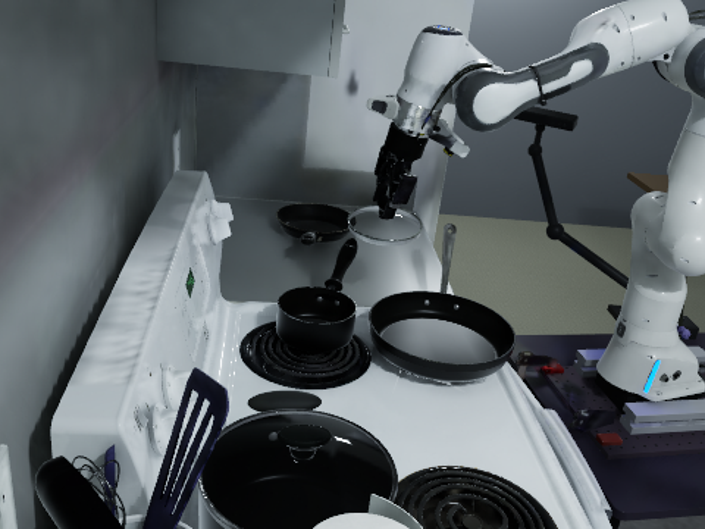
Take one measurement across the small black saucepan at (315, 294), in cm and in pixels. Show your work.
True size ≈ 12.4 cm
Edges: (282, 294), (347, 295)
Size in the image = √((347 - 282)² + (295 - 294)²) = 65 px
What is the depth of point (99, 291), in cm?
90.1
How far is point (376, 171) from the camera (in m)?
1.397
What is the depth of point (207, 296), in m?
1.090
